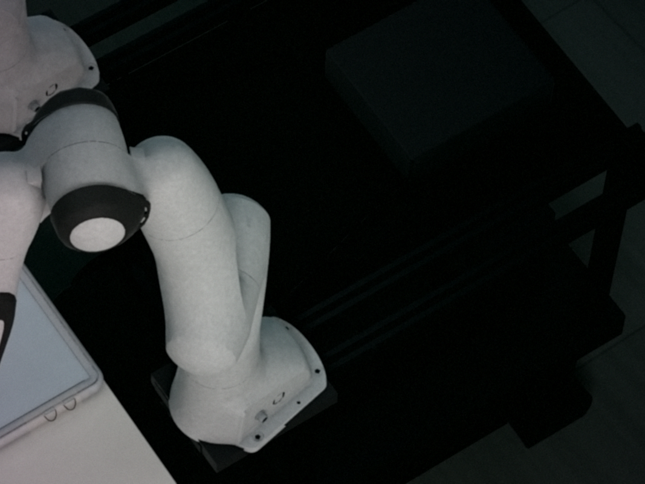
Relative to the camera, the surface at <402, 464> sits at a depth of 5.08 m.
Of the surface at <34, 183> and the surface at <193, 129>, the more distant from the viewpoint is the surface at <193, 129>.
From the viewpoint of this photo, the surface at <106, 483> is 4.37 m away.
